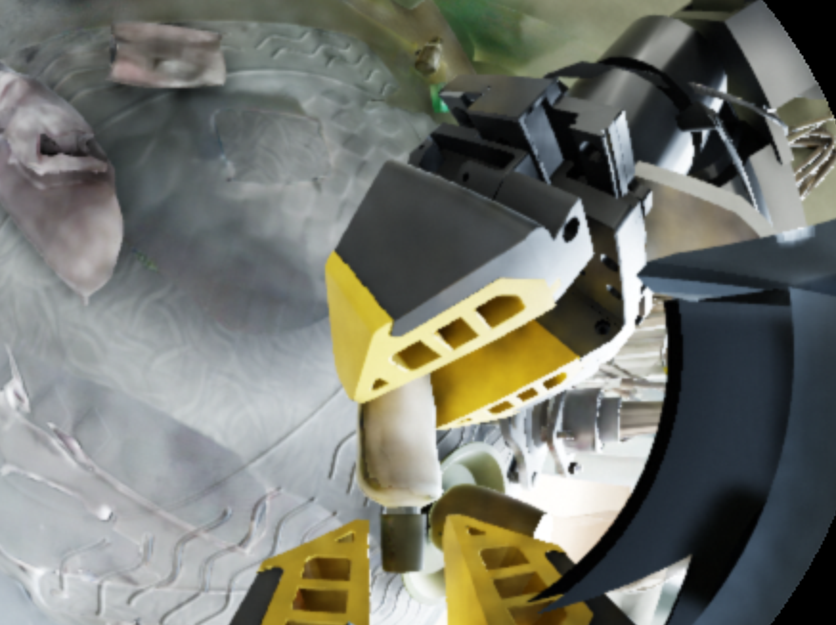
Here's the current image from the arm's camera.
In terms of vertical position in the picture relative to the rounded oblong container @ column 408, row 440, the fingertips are further down.
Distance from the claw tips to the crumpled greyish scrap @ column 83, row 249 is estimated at 16.0 cm.
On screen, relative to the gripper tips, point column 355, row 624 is lower.
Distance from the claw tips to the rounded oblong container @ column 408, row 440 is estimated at 2.8 cm.
